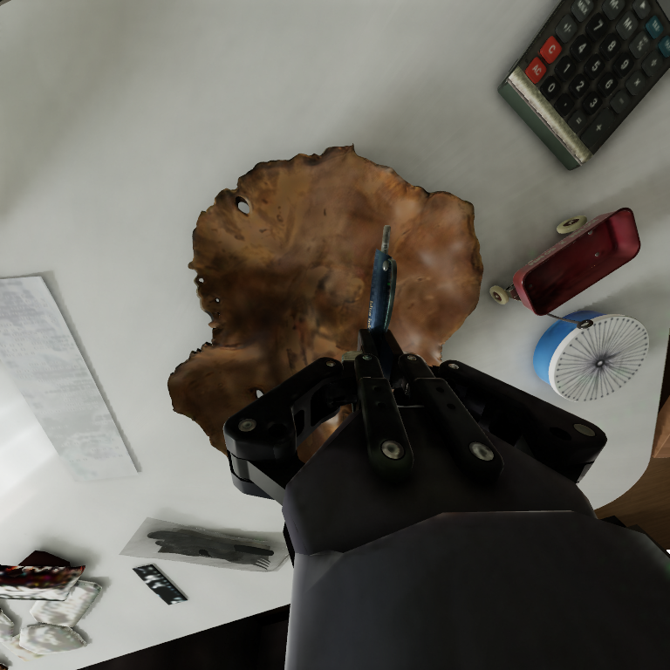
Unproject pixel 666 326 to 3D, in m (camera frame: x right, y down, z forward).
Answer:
(0.394, -0.010, 0.301)

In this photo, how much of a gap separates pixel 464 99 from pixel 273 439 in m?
0.290

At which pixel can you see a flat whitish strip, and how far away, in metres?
(34,315), 0.243 metres

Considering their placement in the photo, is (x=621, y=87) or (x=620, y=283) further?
(x=620, y=283)

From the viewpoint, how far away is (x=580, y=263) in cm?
23.9

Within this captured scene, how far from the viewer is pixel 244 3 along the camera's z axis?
0.180 metres

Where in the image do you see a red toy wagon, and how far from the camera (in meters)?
(615, 247), 0.235 meters

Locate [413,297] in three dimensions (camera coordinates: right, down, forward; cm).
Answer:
(7.5, -3.7, 24.5)

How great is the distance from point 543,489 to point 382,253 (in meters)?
0.119

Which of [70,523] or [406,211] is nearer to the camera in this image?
[406,211]

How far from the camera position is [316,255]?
0.744 feet

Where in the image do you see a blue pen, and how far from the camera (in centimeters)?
(378, 299), 15.0 centimeters

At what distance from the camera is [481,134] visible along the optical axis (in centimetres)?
21.9

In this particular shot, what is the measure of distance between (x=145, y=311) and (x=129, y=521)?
312mm

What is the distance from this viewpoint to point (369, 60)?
196 millimetres

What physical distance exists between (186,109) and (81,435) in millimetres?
356

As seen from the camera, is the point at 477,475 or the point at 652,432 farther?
the point at 652,432

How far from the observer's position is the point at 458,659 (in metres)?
0.027

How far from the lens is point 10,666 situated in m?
0.456

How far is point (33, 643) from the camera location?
421mm
